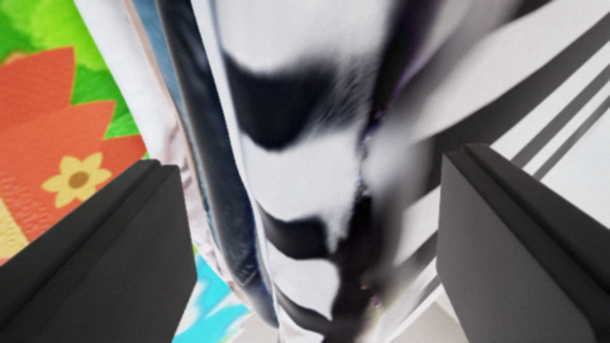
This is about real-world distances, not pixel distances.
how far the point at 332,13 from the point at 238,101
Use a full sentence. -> The point at 238,101 lies at a distance from the point at 332,13 of about 3.3 centimeters.
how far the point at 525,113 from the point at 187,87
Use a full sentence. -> The point at 187,87 lies at a distance from the point at 525,113 of about 12.6 centimeters.
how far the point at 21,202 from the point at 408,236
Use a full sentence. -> The point at 408,236 lies at a distance from the point at 21,202 of about 18.1 centimeters.
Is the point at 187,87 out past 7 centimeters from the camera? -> yes
